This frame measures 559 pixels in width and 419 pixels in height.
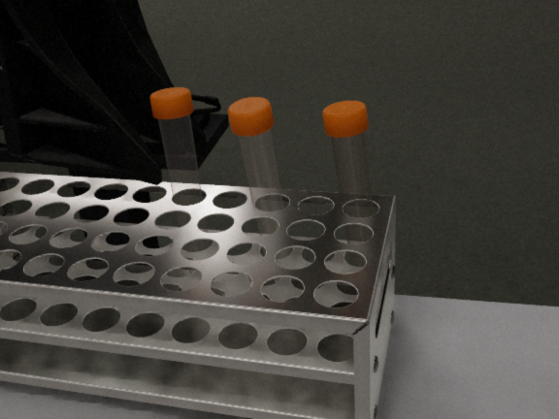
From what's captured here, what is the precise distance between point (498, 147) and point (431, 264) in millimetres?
627

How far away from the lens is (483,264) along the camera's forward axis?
152.8 cm

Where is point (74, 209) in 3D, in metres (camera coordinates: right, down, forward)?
(-0.110, 0.000, 0.366)

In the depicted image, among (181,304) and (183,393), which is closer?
(181,304)

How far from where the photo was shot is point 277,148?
2.091 m

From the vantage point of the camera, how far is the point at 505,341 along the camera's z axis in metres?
0.365

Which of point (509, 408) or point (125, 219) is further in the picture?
point (125, 219)

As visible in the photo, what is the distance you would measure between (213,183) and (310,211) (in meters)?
0.319

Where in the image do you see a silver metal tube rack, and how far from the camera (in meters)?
(323, 352), 0.345 meters

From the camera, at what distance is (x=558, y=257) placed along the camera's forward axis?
153.1 centimetres

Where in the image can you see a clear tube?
(175, 148)

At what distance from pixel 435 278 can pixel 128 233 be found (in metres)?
1.233

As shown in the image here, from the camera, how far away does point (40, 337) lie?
1.074 feet

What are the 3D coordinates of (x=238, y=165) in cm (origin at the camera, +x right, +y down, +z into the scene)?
(-12.1, -13.0, 201.4)

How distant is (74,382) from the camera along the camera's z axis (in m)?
0.340

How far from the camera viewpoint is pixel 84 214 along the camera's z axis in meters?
0.670

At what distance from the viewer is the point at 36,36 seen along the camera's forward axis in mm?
326

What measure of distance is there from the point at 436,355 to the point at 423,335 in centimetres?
1.7

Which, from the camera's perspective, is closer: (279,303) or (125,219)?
(279,303)
